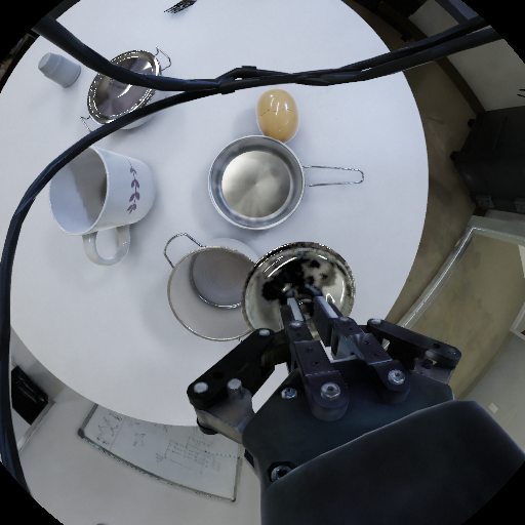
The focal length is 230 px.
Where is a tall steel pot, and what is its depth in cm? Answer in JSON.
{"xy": [194, 290], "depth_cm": 26.8}
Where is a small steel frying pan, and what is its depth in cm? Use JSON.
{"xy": [267, 193], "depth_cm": 24.5}
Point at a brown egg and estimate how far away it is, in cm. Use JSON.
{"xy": [277, 96], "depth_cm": 17.8}
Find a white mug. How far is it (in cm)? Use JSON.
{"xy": [82, 211], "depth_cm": 18.8}
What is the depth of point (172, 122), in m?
0.22
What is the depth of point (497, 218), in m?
0.81
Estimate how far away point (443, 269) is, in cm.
106.4
